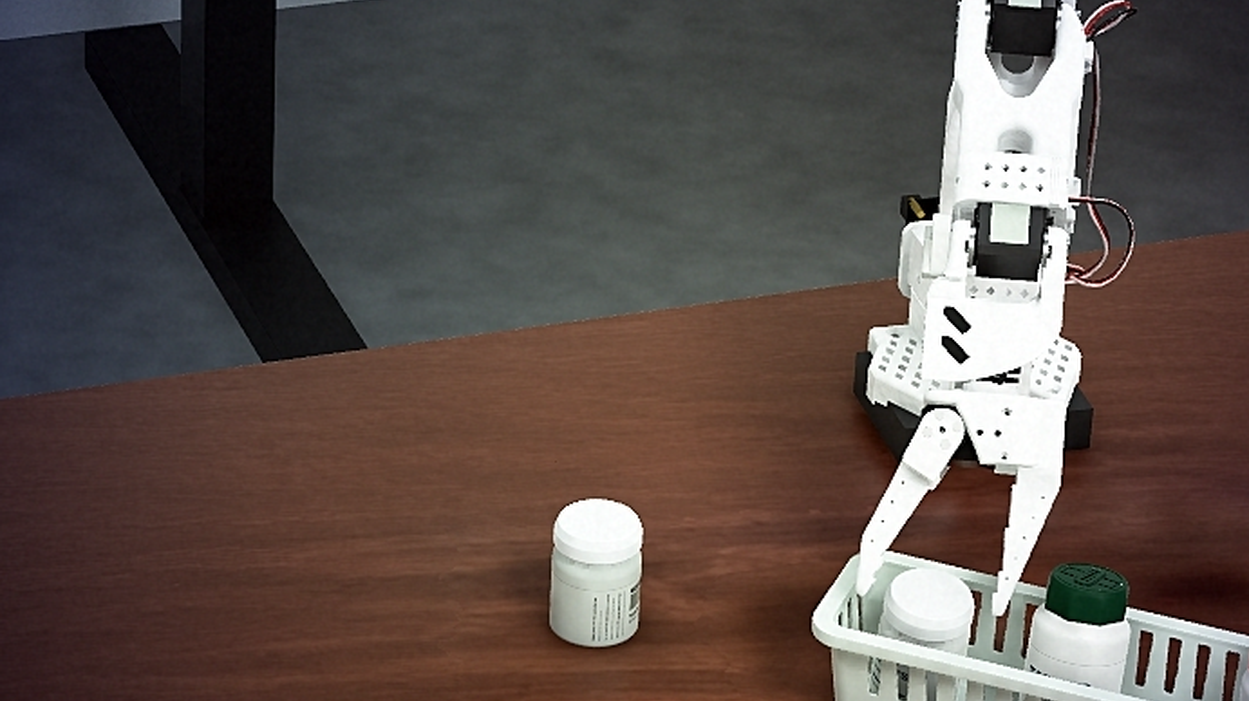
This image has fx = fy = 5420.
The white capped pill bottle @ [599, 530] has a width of 0.04 m.
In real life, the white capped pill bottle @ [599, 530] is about 0.07 m long.
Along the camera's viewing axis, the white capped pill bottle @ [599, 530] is 2.52 m out.
